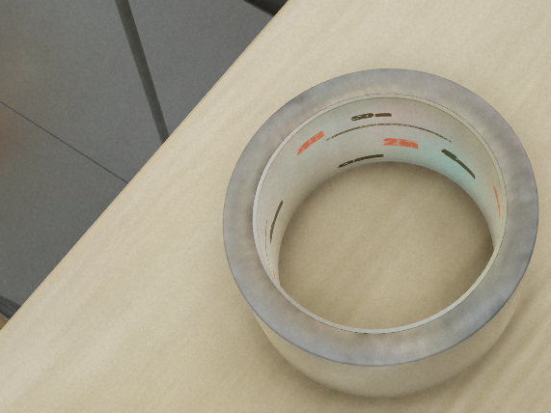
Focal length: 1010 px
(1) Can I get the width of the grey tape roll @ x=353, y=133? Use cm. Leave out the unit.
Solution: 9.4
